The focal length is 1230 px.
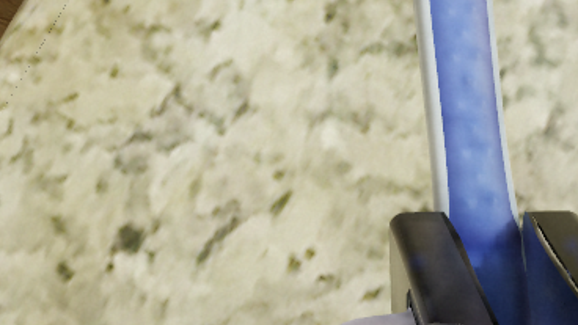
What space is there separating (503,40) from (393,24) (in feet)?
0.087

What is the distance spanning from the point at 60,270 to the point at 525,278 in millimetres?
161

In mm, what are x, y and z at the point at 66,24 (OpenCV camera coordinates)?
(-55, -34, 302)

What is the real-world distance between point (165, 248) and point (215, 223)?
0.014 m

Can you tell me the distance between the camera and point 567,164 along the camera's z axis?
0.990 ft

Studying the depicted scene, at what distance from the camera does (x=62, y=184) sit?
0.301 metres

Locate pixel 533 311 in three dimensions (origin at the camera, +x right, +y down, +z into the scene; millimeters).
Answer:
(31, 19, 163)

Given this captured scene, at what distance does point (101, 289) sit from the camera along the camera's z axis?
0.986ft

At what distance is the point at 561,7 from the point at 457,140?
0.471ft

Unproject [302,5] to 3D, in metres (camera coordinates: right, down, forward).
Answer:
(0.003, -0.039, 0.302)

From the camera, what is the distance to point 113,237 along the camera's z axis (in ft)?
0.987

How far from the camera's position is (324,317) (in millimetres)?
301

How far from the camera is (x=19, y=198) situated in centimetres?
30.1

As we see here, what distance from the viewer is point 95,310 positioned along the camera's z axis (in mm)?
300

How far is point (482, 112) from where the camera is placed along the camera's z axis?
0.172 meters

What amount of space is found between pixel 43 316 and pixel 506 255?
0.535 ft

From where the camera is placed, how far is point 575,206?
0.990 feet
